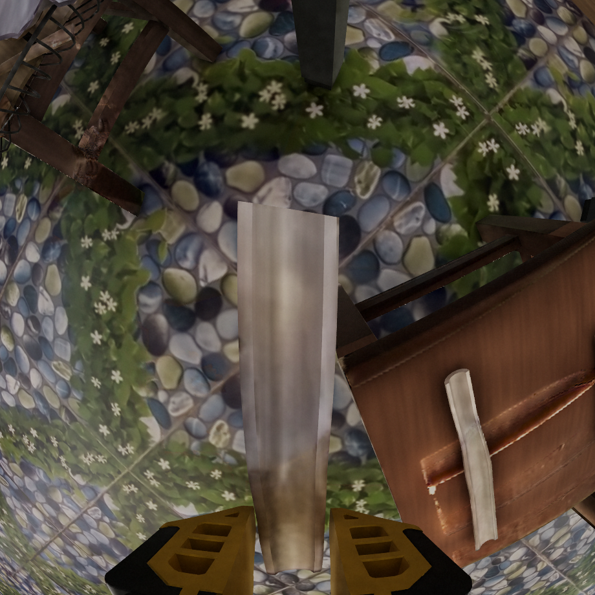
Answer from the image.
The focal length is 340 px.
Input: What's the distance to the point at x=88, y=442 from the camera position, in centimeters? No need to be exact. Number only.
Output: 50
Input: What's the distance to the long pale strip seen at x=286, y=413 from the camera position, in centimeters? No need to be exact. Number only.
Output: 9
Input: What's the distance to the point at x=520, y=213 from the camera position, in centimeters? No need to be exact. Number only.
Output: 39
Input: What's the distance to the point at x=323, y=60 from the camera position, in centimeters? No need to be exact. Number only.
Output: 31
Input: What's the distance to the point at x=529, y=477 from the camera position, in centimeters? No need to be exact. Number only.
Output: 19
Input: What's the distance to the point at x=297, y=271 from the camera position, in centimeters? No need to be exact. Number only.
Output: 8
